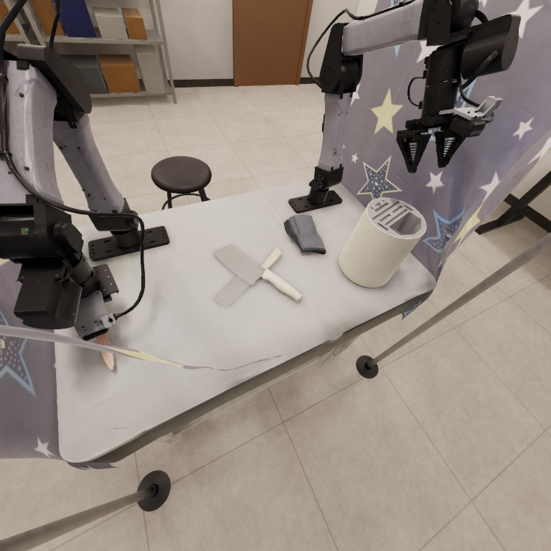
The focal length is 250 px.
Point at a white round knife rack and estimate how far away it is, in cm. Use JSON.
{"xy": [379, 239], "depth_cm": 58.5}
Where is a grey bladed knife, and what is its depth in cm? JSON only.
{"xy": [238, 288], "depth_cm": 66.3}
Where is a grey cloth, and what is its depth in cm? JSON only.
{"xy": [305, 242], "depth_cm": 76.2}
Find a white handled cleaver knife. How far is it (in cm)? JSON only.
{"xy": [235, 260], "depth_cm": 70.8}
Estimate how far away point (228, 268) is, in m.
0.701
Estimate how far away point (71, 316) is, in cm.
36.2
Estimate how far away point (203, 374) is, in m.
0.533
